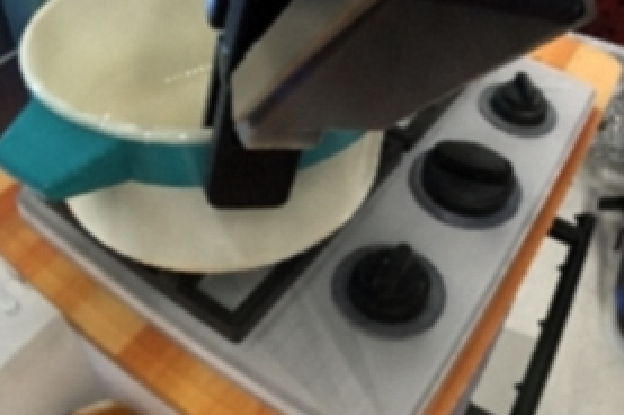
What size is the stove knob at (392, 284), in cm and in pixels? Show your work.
True size ≈ 3.4 cm
Opposite edges: (353, 304), (425, 268)
Size in pixels = √((425 − 353)² + (304 − 268)²) = 80 px
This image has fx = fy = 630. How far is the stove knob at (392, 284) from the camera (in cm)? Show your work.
Distance from the camera = focal length × true size ÷ size in pixels = 630 × 3.4 ÷ 80 = 26.8 cm
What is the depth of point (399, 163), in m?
0.327
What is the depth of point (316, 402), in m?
0.223
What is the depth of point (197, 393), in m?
0.233
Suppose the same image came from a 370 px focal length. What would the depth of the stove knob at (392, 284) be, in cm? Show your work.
Distance from the camera = focal length × true size ÷ size in pixels = 370 × 3.4 ÷ 80 = 15.7 cm
